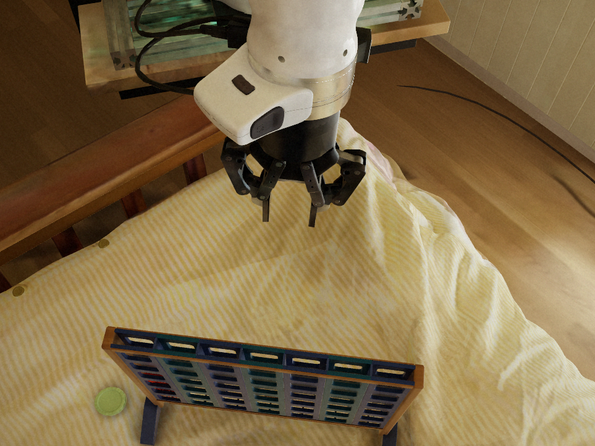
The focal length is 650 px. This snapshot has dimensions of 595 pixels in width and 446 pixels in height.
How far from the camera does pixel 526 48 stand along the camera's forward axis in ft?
6.287

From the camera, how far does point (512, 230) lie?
1.818 meters

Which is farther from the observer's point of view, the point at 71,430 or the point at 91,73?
the point at 91,73

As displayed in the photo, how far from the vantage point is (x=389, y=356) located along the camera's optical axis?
757mm

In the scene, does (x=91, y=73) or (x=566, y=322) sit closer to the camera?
(x=91, y=73)

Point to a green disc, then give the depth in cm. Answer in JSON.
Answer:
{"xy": [117, 398], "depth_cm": 72.9}

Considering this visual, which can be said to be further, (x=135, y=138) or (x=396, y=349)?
(x=135, y=138)

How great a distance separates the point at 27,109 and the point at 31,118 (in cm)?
4.4

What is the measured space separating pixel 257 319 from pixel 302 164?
0.839 feet

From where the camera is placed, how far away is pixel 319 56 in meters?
0.482

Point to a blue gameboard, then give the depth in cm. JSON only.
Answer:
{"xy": [355, 387], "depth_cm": 54.1}

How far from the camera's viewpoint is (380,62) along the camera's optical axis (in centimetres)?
218.4

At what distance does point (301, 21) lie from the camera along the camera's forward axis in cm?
45.2

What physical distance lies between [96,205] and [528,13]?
1483mm

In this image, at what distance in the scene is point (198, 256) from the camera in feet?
2.687

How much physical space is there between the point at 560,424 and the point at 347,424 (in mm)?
229

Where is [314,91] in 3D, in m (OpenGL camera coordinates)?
(0.013, 0.102, -0.504)

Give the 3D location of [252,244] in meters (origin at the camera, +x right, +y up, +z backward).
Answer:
(-0.057, -0.027, -0.821)

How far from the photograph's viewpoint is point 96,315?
77.1 cm
